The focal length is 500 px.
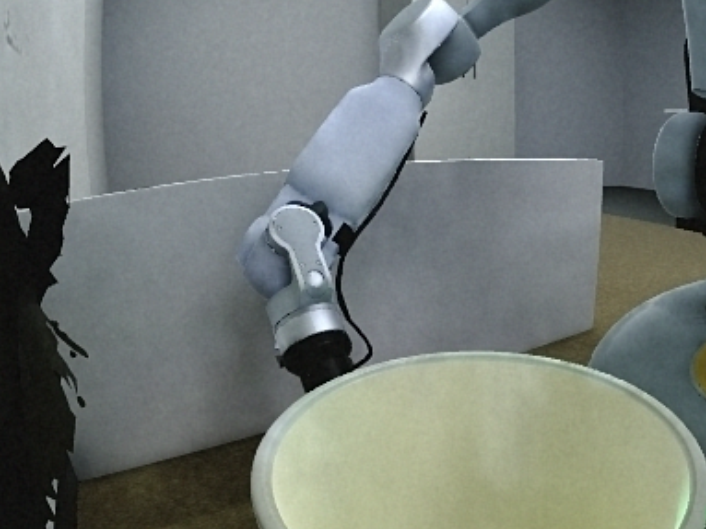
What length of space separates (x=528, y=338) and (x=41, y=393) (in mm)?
901

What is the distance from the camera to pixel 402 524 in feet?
1.317

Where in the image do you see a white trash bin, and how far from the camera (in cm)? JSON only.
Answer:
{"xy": [526, 469], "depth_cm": 37.9}

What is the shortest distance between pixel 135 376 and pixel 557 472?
22.35 inches

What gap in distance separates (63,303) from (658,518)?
69.3cm

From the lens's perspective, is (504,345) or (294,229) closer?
(294,229)

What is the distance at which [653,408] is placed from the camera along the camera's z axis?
276mm

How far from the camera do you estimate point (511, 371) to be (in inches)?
14.70

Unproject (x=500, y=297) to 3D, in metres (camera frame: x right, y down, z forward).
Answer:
(0.281, 0.062, 0.931)

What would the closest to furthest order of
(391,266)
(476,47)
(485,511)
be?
1. (485,511)
2. (476,47)
3. (391,266)

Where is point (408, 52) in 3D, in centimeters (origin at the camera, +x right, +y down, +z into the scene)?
(6.0, -26.0, 57.7)

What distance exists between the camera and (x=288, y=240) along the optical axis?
0.485m

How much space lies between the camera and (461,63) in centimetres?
61.4

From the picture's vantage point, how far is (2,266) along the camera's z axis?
0.288 m

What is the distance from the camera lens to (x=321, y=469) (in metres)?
0.337

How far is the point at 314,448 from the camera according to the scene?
0.331 metres

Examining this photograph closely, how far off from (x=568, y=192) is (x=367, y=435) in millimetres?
786

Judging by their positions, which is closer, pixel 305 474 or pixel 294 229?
pixel 305 474
